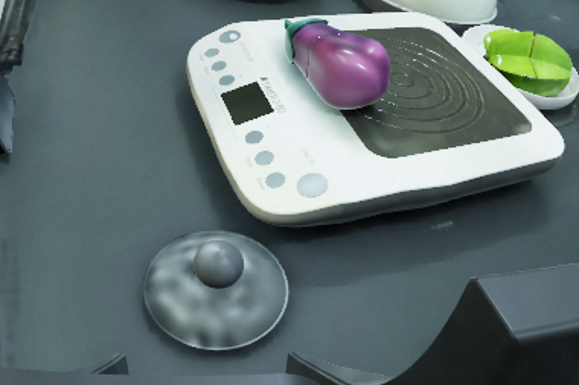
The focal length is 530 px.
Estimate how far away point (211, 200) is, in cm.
25.2
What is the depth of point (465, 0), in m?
0.371
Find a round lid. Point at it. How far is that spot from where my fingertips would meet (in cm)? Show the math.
Where the fingertips would meet: pixel (207, 365), depth ≈ 15.3 cm
Round lid: pixel (239, 286), depth ≈ 19.9 cm
Ahead = object depth - fingertip depth = 19.9 - 15.3 = 4.6 cm
Right of the fingertips ≈ 1.1 cm
Down from the fingertips ≈ -1.3 cm
Distance = √(ahead² + right² + down²) = √(4.6² + 1.1² + (-1.3)²) = 4.9 cm
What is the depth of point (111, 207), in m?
0.245
